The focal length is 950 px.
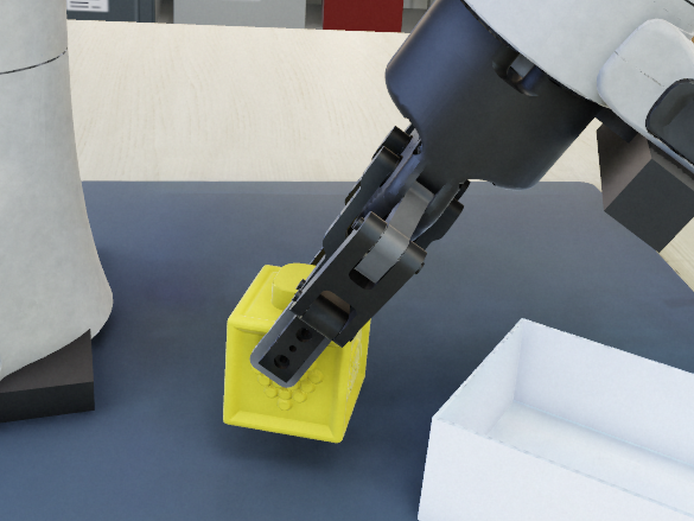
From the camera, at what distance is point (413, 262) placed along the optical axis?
0.321 meters

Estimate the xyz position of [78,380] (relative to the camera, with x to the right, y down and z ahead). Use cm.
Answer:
(-12.0, 5.2, 45.4)

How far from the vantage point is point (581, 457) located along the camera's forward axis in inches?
17.25

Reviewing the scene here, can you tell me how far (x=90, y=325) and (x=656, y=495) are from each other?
282 millimetres

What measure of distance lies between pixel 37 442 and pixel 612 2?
30.9cm

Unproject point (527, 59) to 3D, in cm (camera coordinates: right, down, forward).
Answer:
(6.2, -6.9, 31.7)

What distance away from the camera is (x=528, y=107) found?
31.9 cm

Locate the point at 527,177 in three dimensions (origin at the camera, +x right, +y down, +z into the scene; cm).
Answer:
(6.7, -3.1, 34.3)

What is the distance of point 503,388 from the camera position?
0.455m

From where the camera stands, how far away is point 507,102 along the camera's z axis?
0.319 m

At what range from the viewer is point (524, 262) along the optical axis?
0.615 metres

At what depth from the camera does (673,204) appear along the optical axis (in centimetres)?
31.4

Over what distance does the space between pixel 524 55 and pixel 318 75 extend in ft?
2.293

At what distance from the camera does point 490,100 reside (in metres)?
0.320

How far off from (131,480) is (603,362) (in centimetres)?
21.3

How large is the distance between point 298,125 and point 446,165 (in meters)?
0.519

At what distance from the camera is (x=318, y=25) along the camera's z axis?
2.092 m

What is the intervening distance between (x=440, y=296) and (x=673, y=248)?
191mm
